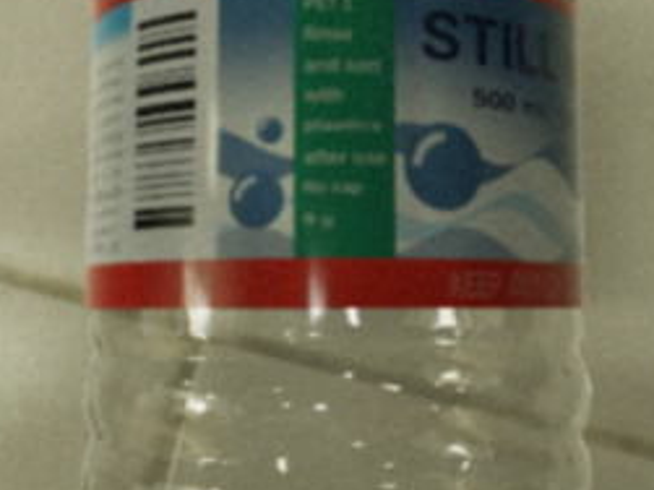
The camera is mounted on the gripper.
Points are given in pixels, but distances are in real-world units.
> How far is it from the spot at pixel (x=162, y=24) over to the spot at pixel (x=504, y=194)? Reply in plain English.
Going straight from the spot at pixel (x=162, y=24) to the spot at pixel (x=504, y=194) covers 4 cm.
> Does the camera see the spot at pixel (x=32, y=69) from a shorter distance than the spot at pixel (x=264, y=84)?
no
> Work out how far the spot at pixel (x=32, y=69) is from the spot at pixel (x=264, y=84). Reply in plain English.
The distance separating the spot at pixel (x=32, y=69) and the spot at pixel (x=264, y=84) is roughly 9 cm.
> Does the spot at pixel (x=162, y=24) fall at a range of less than 17 cm from the camera?
yes
> Estimate how far from the lens the spot at pixel (x=504, y=194) is. Reply in plain English.
Judging by eye, the spot at pixel (x=504, y=194) is 11 cm from the camera.
> Would you say the spot at pixel (x=298, y=181) sits under 8 cm away from the camera?
no
> distance camera the spot at pixel (x=313, y=16)
Reply in plain English.
In camera coordinates, the spot at pixel (x=313, y=16) has a depth of 11 cm.
> please estimate depth for the spot at pixel (x=188, y=280)
Reply in plain English.
The camera's distance to the spot at pixel (x=188, y=280) comes out to 11 cm.
